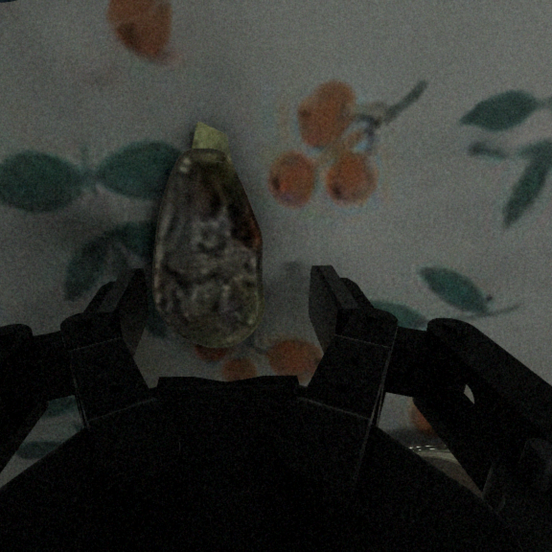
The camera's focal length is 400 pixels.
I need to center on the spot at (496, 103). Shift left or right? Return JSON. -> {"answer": "right"}
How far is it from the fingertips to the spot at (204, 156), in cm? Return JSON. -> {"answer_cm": 5.0}
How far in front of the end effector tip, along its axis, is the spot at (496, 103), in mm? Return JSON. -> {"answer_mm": 19}
